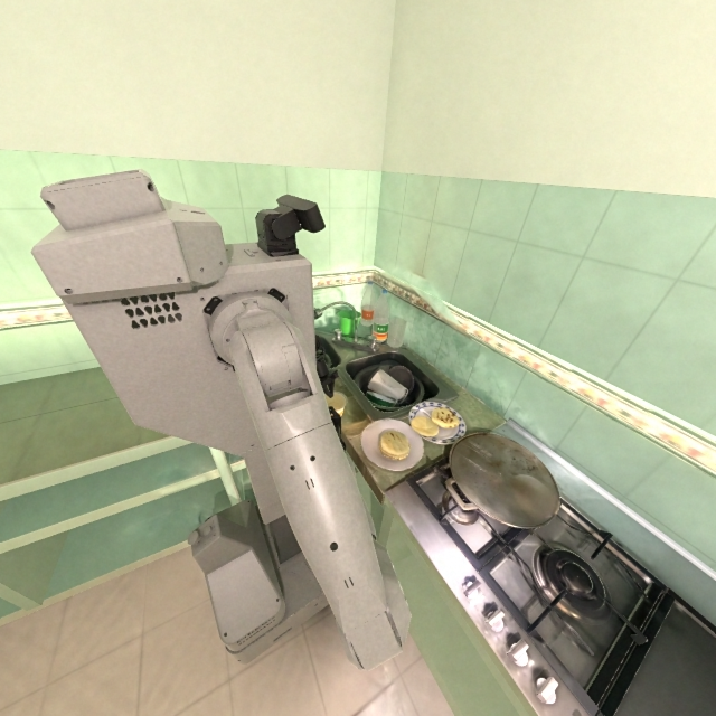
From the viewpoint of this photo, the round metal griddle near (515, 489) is 829 mm away.
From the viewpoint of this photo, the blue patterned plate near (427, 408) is 1146 mm away.
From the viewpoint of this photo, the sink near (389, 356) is 1506 mm away.
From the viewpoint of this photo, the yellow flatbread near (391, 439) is 950 mm away.
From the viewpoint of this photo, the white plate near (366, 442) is 981 mm away.
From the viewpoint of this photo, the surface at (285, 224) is 545 mm away.
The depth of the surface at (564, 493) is 869 mm.
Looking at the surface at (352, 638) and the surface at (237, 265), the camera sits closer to the surface at (352, 638).
